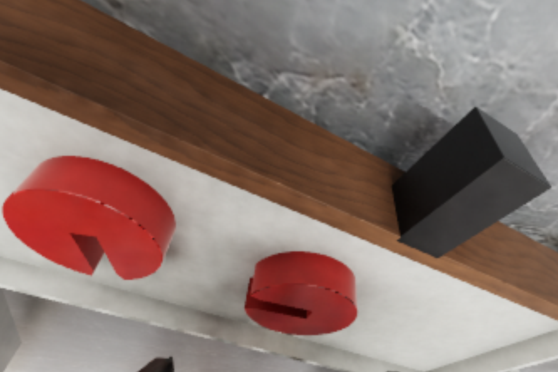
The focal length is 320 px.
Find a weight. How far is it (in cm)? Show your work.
Position in the image: (324, 292)
Endpoints: (246, 293), (356, 293)
Size in pixels = 356 - 246 = 110 px
Physical size ≈ 4.0 cm
Depth = focal length × physical size / size in pixels = 320 × 4.0 / 110 = 11.6 cm
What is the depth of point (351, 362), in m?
0.188
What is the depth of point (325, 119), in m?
0.097
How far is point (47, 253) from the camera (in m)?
0.105
